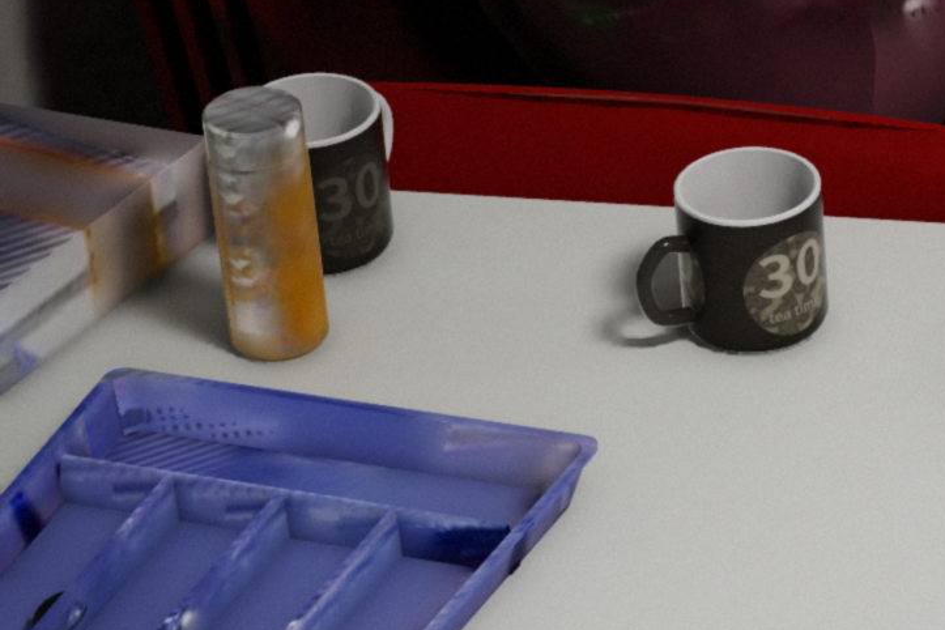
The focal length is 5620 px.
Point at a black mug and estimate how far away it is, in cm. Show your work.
Location: (743, 222)
Edges: (731, 149), (731, 351)
Span in pixels = 351 - 149 = 202 px
True span ≈ 11.9 cm
Distance = focal length · true span / span in pixels = 5620 · 11.9 / 202 = 331.1 cm
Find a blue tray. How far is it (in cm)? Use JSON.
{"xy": [327, 553], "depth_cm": 308.6}
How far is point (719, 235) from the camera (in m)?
3.192
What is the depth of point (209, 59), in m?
3.789
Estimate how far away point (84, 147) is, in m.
3.348
